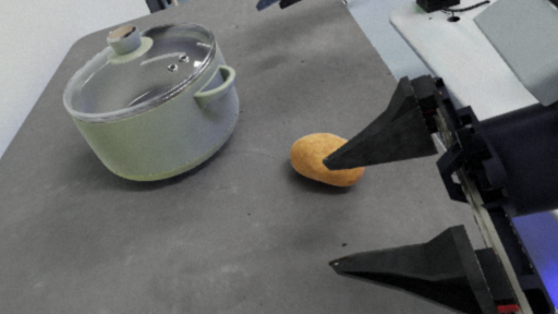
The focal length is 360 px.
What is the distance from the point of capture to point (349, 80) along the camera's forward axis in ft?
2.00

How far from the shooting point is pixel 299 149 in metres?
0.45

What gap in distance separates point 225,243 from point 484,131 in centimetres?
30.6

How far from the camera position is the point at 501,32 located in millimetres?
171

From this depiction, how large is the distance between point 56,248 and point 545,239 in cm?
80.3

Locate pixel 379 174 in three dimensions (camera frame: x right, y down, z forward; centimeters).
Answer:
(11.4, 2.2, 46.4)

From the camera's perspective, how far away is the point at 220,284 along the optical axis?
0.40m

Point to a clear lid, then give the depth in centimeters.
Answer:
[146,69], 44.2 centimeters

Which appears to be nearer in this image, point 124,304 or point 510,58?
point 510,58

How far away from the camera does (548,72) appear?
14.6 cm

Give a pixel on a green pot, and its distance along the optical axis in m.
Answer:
(201, 121), 0.469 m

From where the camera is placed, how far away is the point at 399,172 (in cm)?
46.2

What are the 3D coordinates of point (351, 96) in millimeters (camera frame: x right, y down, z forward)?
(102, -95, 581)

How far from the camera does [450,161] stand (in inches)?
8.69

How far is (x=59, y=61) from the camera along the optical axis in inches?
36.97

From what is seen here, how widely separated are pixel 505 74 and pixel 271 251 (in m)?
0.41

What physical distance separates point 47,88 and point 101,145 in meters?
0.55
